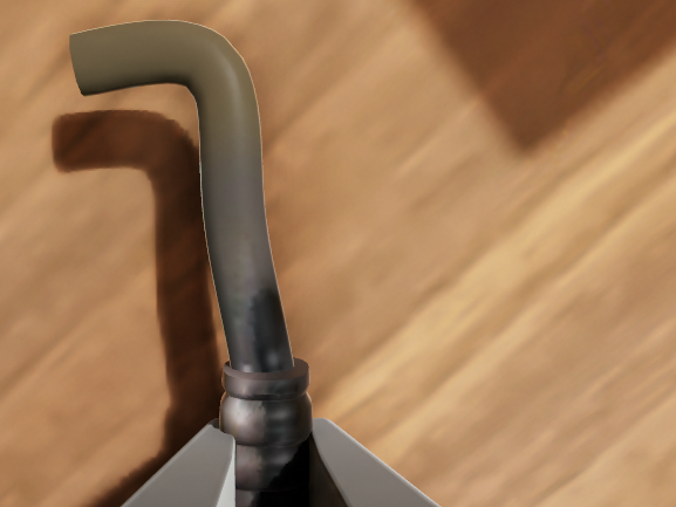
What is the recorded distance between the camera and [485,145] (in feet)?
0.29

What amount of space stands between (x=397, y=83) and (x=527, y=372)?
43 mm

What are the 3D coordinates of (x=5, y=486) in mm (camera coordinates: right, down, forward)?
(-47, 33, 90)

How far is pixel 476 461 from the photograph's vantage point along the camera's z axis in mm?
98

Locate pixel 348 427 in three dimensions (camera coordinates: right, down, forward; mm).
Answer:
(1, 24, 95)

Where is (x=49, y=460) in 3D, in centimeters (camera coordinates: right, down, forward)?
(-4.1, 2.9, 9.0)

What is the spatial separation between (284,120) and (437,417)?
46 mm

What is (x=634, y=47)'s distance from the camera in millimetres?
89

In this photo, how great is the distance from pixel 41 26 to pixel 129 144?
0.056 ft

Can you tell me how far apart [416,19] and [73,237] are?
50 millimetres

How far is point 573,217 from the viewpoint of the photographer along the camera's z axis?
93 mm

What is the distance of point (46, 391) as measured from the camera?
0.09m

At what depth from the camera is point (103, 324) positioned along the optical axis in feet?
0.29

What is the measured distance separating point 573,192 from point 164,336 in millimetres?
56

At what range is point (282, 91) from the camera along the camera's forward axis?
0.09m

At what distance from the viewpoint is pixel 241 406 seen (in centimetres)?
6.8

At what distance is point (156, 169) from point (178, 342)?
23 millimetres

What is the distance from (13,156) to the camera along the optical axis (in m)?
0.08
